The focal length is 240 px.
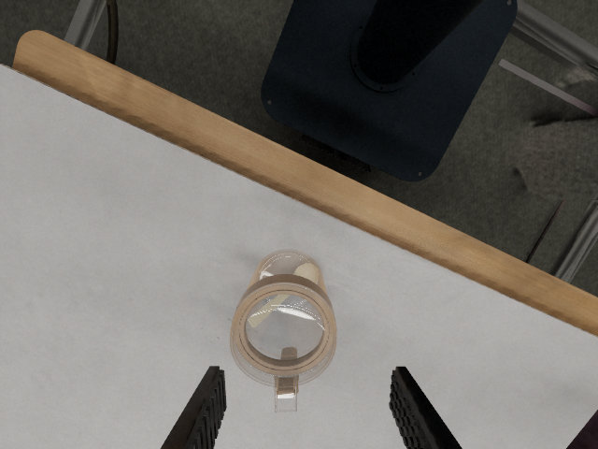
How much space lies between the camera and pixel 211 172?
0.248 m

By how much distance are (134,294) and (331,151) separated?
65.4 cm

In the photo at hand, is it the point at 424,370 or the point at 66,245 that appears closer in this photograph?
the point at 66,245

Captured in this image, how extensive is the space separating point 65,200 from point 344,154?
679 mm

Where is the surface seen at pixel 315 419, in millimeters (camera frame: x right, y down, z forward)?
(21, 254, 307)

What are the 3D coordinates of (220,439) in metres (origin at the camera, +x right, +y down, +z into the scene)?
(-0.103, 0.283, 0.310)

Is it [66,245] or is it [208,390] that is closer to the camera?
[208,390]

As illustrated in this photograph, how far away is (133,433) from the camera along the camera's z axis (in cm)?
30.7

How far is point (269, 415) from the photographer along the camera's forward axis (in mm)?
305

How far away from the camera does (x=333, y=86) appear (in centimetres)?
61.8

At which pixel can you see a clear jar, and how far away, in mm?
[275,324], 153 mm

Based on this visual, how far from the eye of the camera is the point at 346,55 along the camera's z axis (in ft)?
1.987

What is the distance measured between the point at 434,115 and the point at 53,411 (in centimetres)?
92.2

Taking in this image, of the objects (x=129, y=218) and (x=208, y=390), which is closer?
(x=208, y=390)

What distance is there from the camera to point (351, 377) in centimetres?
29.6

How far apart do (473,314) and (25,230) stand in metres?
0.519

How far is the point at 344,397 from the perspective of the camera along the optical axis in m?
0.301

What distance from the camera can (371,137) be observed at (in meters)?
0.642
